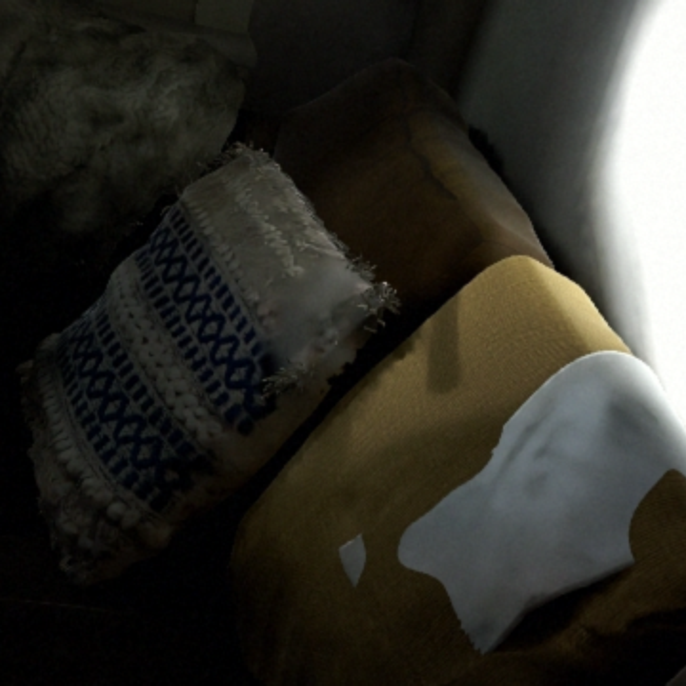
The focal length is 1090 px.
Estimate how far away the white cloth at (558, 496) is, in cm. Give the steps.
True size: about 25.1 cm
Endpoints: (446, 587), (672, 406)
Size in the image = sqrt((672 - 446)^2 + (587 - 406)^2) = 290 px
Distance = focal length * true size / size in the image = 1090 * 25.1 / 290 = 94.3 cm
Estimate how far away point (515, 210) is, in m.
1.34
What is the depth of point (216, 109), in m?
1.65
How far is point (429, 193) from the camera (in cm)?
131.8
